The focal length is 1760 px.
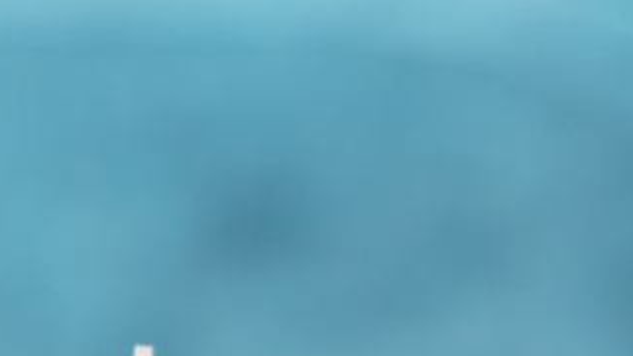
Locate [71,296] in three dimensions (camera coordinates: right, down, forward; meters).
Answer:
(-0.026, 0.012, 0.185)

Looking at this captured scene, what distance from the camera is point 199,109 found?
17.5 cm

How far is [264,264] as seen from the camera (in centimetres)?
18.6

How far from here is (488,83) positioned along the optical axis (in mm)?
177

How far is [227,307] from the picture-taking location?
0.617ft

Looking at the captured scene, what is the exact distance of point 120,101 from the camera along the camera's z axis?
0.174 meters

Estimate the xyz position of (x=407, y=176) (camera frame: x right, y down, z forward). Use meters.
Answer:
(0.009, 0.000, 0.181)

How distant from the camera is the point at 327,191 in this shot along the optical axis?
0.595 feet

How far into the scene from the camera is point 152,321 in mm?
188

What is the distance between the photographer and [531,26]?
176 millimetres

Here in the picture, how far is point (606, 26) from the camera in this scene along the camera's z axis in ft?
0.584

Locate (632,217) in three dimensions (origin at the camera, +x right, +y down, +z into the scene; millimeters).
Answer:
(33, 4, 186)
